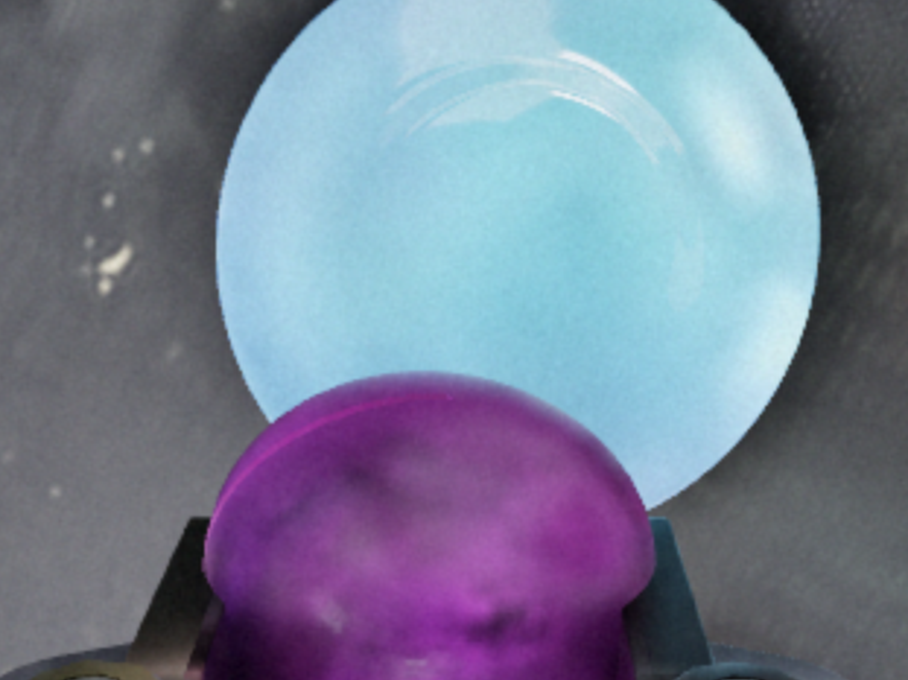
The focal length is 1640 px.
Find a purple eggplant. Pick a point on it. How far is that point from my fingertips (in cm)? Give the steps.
Where the fingertips would meet: at (431, 607), depth ≈ 16.9 cm
Purple eggplant: at (451, 558), depth ≈ 13.4 cm
Forward = object depth − fingertip depth = 13.4 − 16.9 = -3.5 cm
Right of the fingertips ≈ 0.2 cm
Down from the fingertips ≈ -0.8 cm
Straight-line distance = √(forward² + right² + down²) = √((-3.5)² + 0.2² + (-0.8)²) = 3.6 cm
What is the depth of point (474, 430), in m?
0.142
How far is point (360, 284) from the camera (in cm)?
27.0
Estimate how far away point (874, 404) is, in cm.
28.4
